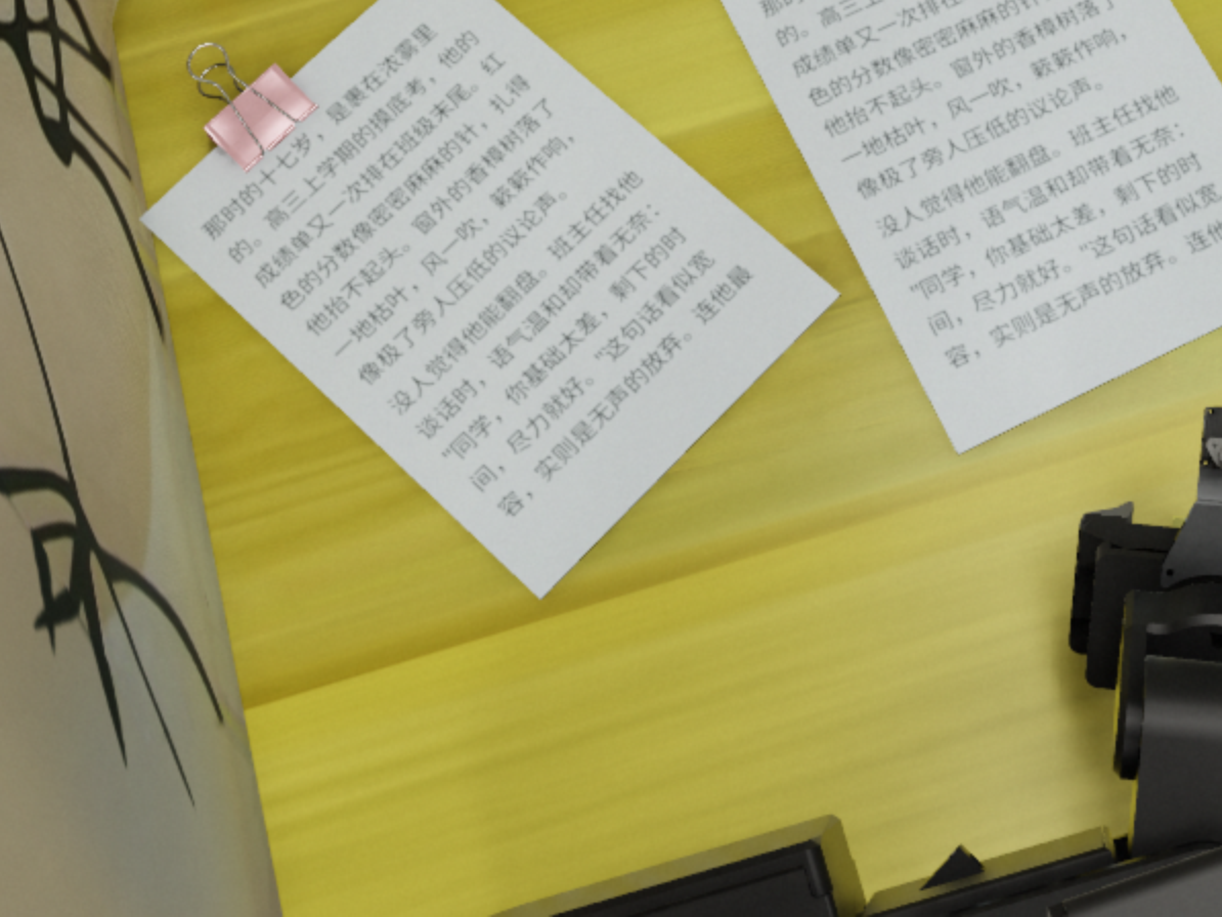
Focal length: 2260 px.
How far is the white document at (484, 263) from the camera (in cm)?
113.0
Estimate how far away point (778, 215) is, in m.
1.133
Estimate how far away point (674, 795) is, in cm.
103.3
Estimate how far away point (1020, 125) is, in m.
1.143
